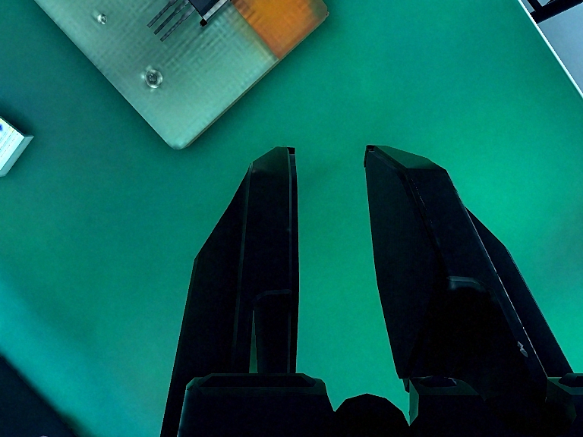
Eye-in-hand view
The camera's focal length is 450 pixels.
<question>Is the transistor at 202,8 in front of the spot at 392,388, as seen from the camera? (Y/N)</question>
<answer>Y</answer>
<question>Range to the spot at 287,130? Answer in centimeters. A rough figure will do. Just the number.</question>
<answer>14</answer>
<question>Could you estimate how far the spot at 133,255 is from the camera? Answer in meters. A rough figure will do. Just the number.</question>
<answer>0.15</answer>
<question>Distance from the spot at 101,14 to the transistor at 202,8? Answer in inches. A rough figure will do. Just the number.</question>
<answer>1</answer>
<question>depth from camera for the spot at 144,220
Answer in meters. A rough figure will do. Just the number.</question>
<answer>0.15</answer>
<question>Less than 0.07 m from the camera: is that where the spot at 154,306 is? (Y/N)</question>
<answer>N</answer>
